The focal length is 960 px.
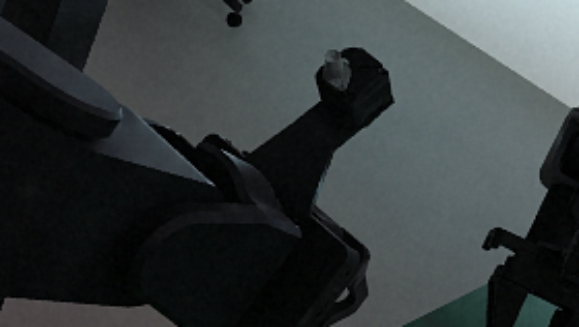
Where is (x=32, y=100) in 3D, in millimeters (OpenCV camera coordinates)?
(-78, -19, 310)

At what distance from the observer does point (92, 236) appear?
338mm

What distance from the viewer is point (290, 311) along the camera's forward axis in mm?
426

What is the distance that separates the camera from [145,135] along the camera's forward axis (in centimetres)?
37.3

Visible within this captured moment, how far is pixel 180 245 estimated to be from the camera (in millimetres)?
358

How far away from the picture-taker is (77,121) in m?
0.31

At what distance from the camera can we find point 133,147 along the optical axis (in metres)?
0.35

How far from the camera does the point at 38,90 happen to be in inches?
12.17

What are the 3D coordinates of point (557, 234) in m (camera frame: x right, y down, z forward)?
(0.174, 0.047, 0.607)

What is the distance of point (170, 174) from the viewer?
1.137 ft

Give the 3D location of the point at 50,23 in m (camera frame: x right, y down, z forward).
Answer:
(-0.185, -0.110, 0.791)

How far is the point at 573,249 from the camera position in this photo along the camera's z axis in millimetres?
528
